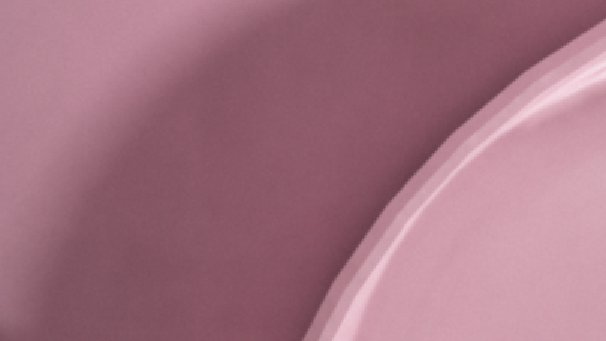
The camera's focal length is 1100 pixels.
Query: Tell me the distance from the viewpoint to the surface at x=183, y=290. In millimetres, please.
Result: Roughly 148 mm.
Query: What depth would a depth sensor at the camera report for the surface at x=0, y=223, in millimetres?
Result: Roughly 145 mm.
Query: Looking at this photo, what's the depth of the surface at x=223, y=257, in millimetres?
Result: Roughly 147 mm.
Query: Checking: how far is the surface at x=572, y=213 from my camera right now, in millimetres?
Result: Roughly 145 mm.
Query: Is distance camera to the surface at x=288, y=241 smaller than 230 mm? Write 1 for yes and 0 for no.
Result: 1
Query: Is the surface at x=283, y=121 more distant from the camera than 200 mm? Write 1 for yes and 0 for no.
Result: 0
